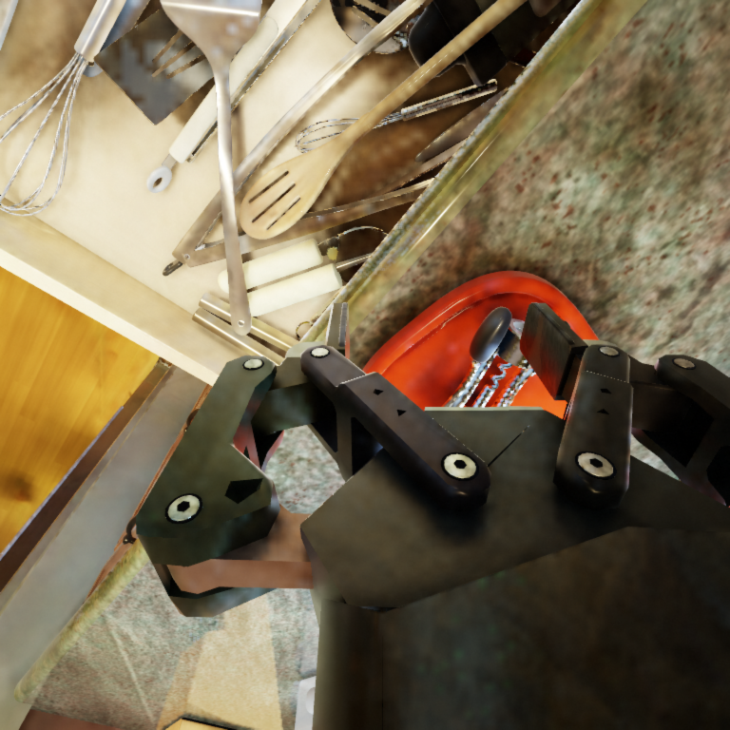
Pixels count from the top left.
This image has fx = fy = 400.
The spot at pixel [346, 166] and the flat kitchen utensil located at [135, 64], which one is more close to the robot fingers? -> The spot at pixel [346, 166]
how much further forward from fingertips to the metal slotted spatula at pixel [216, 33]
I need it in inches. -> 7.9 inches
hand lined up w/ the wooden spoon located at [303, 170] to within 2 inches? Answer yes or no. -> No
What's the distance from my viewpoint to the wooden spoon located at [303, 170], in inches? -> 12.9 inches
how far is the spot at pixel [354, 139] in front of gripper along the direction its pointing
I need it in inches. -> 8.0 inches
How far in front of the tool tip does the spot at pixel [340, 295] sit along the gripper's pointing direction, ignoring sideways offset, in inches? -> 3.7 inches
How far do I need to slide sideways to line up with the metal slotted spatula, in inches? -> 5.1 inches left
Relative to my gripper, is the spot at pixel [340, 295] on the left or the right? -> Left
